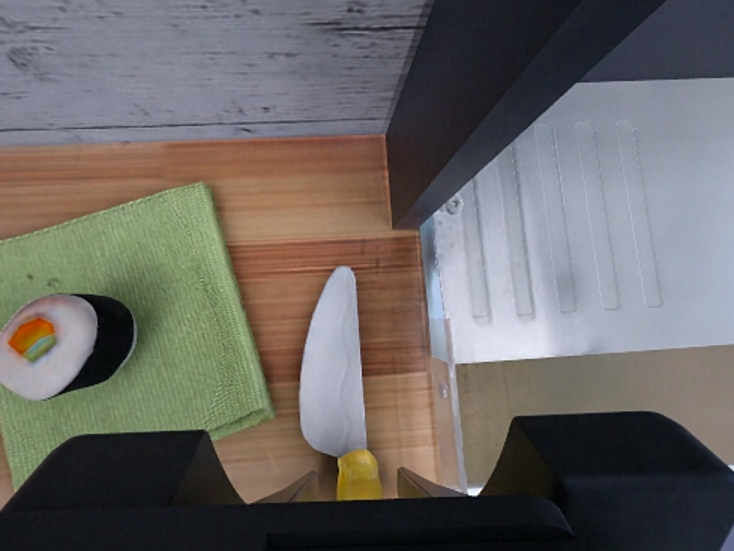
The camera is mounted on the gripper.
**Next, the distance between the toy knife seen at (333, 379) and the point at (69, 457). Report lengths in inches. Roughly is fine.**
approx. 4 in

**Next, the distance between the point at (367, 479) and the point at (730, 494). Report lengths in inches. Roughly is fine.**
approx. 5 in

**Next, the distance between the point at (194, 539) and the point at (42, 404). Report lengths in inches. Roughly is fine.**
approx. 6 in

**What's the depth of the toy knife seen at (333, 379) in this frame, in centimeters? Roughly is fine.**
approx. 15 cm

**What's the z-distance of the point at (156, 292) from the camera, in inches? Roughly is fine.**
approx. 6 in

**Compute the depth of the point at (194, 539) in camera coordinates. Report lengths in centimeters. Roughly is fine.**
approx. 3 cm

